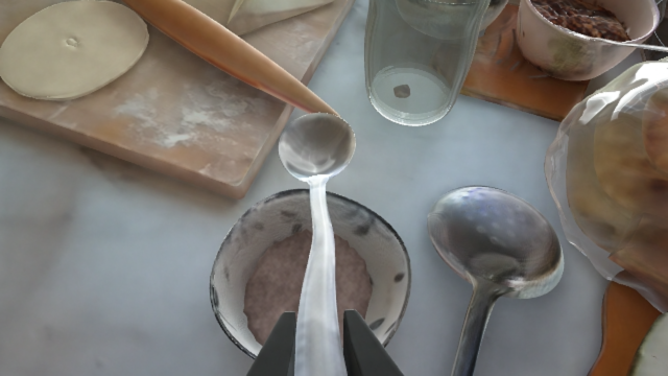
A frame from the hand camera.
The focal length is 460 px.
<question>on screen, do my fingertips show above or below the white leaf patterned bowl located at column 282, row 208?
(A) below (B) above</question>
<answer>(A)</answer>
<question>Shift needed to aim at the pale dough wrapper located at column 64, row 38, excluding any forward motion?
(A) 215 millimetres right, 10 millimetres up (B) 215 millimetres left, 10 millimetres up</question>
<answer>(B)</answer>
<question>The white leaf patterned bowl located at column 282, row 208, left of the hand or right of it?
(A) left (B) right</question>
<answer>(A)</answer>
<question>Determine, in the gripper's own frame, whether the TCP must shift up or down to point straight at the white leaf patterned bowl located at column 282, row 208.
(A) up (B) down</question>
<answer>(B)</answer>
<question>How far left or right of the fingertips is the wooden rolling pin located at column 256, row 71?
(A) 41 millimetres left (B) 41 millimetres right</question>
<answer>(A)</answer>
